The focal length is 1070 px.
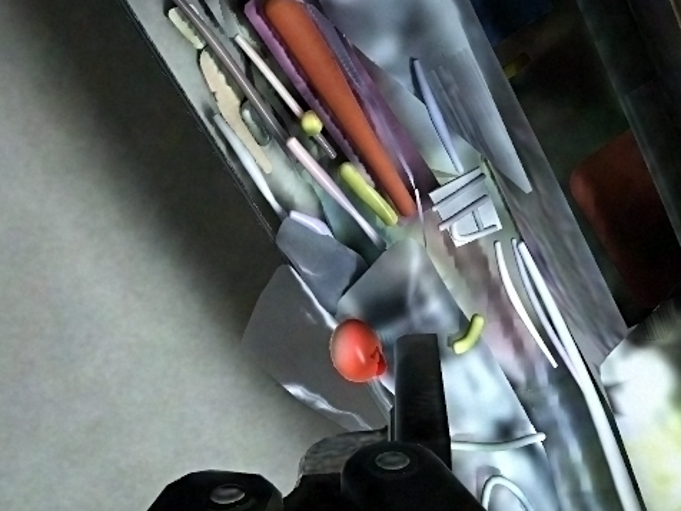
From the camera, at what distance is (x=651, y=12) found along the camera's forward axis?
1.152ft

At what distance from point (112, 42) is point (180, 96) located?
0.763 metres

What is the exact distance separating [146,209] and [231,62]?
0.802 meters

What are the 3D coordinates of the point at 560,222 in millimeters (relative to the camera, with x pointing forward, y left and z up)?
(485, -100, 15)

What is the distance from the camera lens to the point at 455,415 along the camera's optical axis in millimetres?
484

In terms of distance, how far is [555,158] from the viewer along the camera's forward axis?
533 millimetres

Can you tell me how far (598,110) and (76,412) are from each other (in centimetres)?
93.0

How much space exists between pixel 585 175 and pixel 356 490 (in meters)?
0.377

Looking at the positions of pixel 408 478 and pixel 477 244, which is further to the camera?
pixel 477 244

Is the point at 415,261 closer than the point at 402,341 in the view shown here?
No

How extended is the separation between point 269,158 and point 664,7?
0.216 metres

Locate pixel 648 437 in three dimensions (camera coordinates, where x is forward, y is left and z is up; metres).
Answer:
(0.508, -0.148, -0.087)

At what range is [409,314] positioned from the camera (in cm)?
46.6

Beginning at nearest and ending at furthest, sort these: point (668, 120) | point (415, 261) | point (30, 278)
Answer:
point (668, 120), point (415, 261), point (30, 278)

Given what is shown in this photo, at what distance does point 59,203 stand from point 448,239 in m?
0.769

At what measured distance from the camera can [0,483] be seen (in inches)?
51.79

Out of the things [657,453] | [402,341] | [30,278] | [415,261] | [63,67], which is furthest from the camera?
[30,278]

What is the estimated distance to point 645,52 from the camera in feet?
1.226

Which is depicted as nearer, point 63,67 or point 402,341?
point 402,341

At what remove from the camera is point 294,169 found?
0.509 meters

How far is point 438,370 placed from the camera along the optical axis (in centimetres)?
15.0

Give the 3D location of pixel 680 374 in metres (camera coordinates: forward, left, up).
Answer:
(0.484, -0.156, -0.054)

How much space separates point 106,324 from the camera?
1271 millimetres
